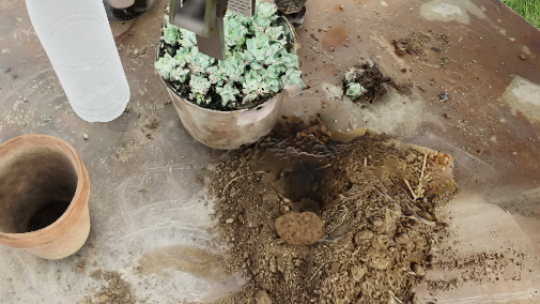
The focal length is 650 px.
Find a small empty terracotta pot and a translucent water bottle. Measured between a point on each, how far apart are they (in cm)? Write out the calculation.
Small empty terracotta pot: pixel (21, 194), depth ~ 66.1 cm
Translucent water bottle: pixel (103, 92), depth ~ 69.1 cm
Gap across the image ~ 13.2 cm
Depth gap = 69.1 - 66.1 = 3.0 cm
Total distance = sqrt(gap across the image**2 + depth gap**2) = sqrt(13.2**2 + 3.0**2) = 13.5 cm
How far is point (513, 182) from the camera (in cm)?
67.6
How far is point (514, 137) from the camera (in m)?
0.70
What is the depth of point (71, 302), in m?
0.65
